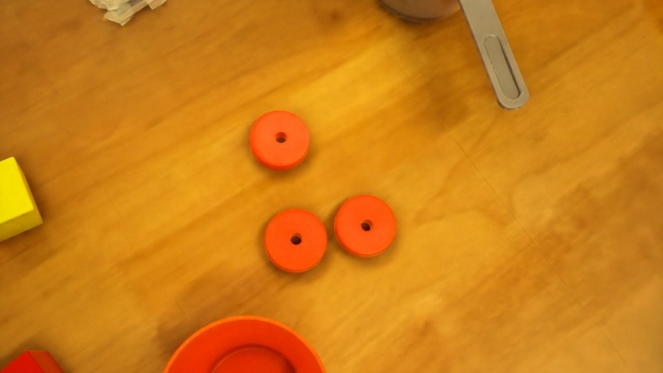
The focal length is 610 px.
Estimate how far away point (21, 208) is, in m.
0.333
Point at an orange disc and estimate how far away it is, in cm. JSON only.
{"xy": [312, 225], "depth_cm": 36.3}
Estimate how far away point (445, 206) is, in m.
0.385
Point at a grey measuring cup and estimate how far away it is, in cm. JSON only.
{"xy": [485, 18], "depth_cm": 35.7}
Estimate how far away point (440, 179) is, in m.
0.390
